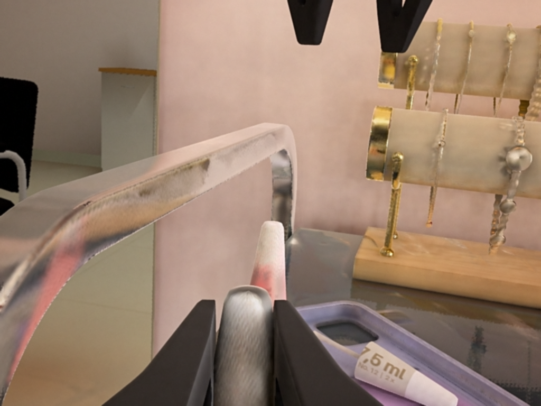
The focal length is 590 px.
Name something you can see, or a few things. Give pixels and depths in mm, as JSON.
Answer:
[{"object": "silver bracelet", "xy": [521, 160], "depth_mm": 382}, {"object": "gold bracelet", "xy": [513, 35], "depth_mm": 423}, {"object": "bracelet display stand", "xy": [447, 274], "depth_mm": 418}]

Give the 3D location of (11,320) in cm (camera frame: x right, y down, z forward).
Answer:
(-6.4, 2.9, 14.7)

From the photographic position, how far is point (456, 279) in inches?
16.44

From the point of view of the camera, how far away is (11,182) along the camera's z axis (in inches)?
26.20

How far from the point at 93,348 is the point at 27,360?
0.305ft

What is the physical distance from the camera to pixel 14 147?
655 millimetres

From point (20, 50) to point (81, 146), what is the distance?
0.119 meters

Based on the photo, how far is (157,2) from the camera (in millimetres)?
583

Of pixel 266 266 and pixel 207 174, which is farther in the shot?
pixel 207 174

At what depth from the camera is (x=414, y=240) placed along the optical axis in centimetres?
49.4

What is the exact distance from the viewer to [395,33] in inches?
10.08

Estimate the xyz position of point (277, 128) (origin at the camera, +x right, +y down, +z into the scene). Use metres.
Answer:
(0.005, -0.055, 0.438)

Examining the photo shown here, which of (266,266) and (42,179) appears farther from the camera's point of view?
(42,179)

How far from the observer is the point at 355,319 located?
0.358 m

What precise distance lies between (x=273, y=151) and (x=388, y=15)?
187 millimetres

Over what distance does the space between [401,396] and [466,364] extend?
62 millimetres

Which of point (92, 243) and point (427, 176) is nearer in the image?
point (92, 243)

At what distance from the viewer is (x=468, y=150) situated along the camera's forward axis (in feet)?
1.284
